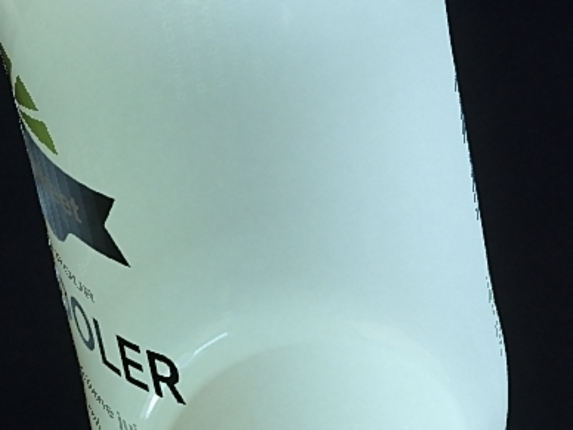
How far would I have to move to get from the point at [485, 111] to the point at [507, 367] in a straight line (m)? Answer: It comes to 0.041 m.
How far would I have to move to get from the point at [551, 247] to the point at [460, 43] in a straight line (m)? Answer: It comes to 0.036 m.
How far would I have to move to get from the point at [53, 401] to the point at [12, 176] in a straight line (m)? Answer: It comes to 0.037 m.
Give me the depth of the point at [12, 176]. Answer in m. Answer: 0.611 m, roughly.
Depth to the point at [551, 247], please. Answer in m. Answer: It's roughly 0.592 m from the lens.
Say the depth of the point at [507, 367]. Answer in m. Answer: About 0.581 m.
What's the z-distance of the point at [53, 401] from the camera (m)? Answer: Maybe 0.587 m.
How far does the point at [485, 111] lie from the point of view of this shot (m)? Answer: Somewhere near 0.608 m.
